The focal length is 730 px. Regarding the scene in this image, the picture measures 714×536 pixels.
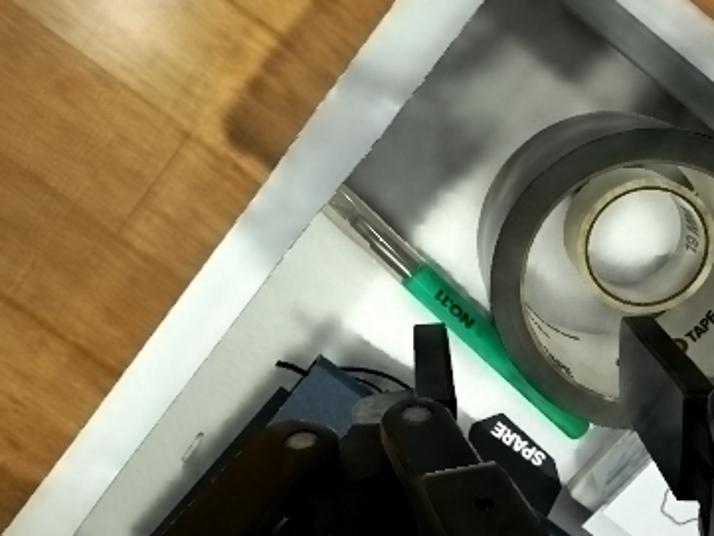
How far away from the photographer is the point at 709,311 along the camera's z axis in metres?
0.251

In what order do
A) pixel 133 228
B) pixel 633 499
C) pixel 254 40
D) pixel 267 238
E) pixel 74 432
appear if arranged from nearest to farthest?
1. pixel 267 238
2. pixel 633 499
3. pixel 254 40
4. pixel 133 228
5. pixel 74 432

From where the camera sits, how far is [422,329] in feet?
0.522

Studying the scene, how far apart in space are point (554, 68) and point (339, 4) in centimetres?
51.4

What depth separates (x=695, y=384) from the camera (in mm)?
129

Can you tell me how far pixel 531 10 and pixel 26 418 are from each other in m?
0.812

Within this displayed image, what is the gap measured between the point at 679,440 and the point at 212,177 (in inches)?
27.39

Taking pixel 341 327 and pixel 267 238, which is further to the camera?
pixel 341 327

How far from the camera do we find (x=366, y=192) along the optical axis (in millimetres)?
269

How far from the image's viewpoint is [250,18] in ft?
2.386

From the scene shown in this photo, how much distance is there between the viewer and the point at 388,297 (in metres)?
0.281

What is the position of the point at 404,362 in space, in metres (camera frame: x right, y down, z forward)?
(0.019, 0.036, 0.288)

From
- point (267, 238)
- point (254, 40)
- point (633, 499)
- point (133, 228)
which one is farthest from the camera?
point (133, 228)

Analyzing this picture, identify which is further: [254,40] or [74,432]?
[74,432]

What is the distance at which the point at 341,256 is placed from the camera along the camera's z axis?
277 mm

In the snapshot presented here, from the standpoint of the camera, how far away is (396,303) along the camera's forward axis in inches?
11.07

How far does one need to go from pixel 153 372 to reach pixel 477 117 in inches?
5.43

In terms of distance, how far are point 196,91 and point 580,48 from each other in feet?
1.877

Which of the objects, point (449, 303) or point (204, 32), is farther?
point (204, 32)

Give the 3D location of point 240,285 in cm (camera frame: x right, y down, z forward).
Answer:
(-3.2, 0.4, 20.4)

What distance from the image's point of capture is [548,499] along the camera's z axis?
11.85 inches

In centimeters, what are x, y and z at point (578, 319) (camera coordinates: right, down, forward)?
(8.6, 2.0, 27.9)

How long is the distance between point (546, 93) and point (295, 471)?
0.188m
